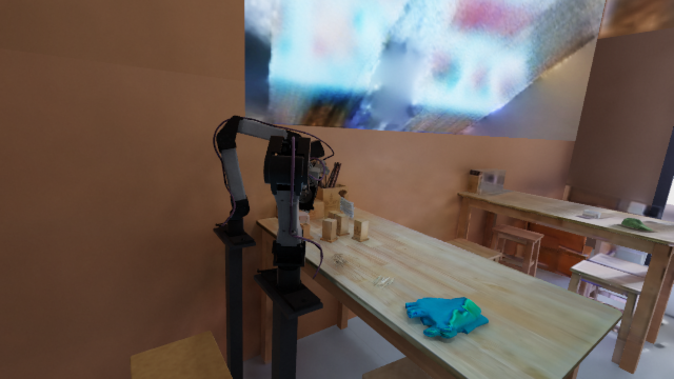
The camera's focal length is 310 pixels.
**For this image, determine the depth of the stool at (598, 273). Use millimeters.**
1820 millimeters.

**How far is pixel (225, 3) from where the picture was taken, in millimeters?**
1201 millimeters.

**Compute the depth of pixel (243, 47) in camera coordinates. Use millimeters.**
1272 millimeters.

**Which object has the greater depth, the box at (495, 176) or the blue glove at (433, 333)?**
The box.

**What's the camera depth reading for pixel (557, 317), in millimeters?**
809 millimeters.

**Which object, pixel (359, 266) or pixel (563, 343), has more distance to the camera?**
Pixel (359, 266).

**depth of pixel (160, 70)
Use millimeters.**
1121 millimeters.

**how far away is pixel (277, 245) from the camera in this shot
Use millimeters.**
785 millimeters.

